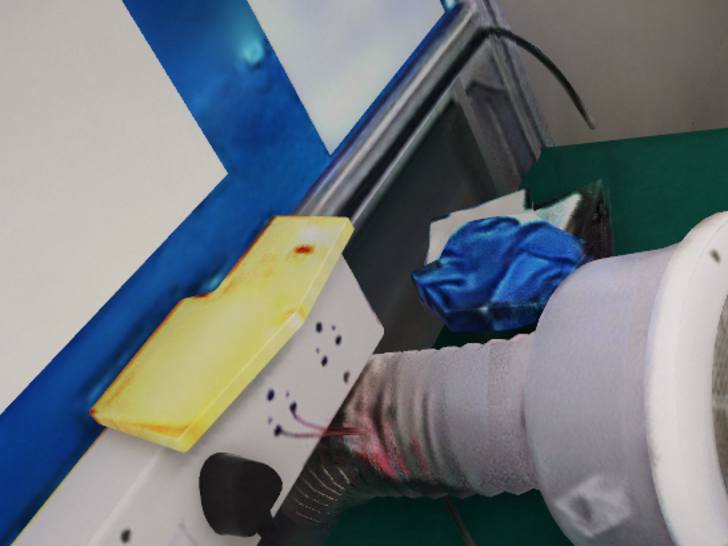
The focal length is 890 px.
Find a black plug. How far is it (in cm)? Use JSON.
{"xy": [235, 483], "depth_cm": 43.3}
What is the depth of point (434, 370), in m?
0.53
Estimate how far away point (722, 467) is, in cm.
37.9
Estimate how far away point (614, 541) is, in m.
0.42
